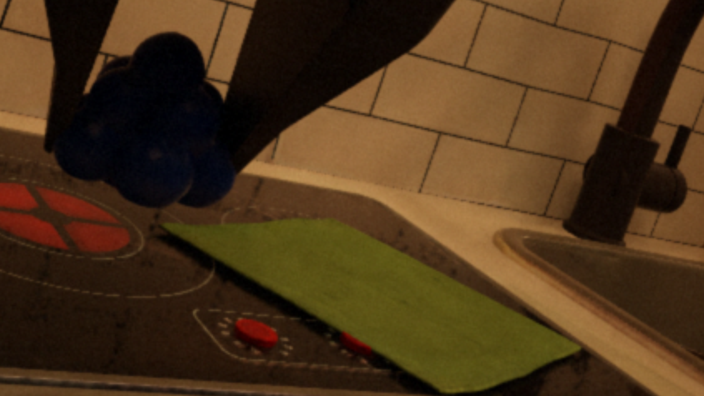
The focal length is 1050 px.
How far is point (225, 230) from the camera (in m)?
0.365
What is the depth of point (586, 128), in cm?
62.2
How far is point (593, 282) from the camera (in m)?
0.564
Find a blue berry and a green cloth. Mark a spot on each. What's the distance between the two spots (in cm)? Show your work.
Blue berry: pixel (148, 158), depth: about 24.0 cm
Green cloth: pixel (285, 260), depth: about 35.5 cm
Offset in the image plane: about 5.7 cm
Depth offset = 35.5 - 24.0 = 11.5 cm
Straight-line distance = sqrt(offset in the image plane^2 + depth offset^2) = sqrt(5.7^2 + 11.5^2) = 12.8 cm
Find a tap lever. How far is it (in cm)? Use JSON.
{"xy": [679, 145], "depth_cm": 62.0}
